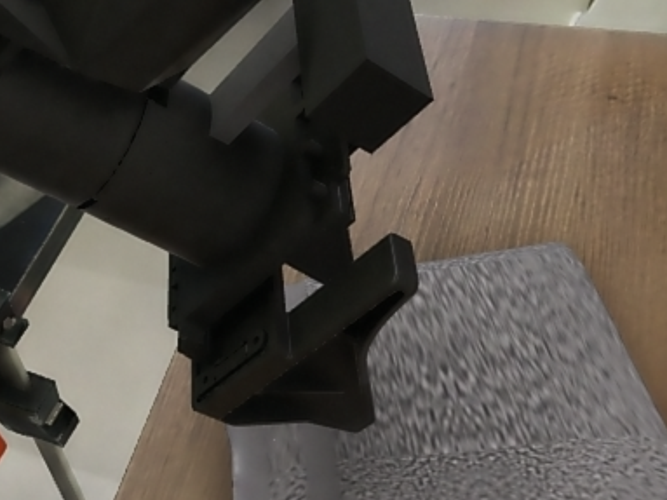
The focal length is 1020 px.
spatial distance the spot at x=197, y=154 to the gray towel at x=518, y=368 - 22.5 cm.
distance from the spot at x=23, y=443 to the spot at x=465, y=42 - 87.9 cm.
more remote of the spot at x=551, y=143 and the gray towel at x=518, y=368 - The spot at x=551, y=143.
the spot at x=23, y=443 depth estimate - 130.9 cm.
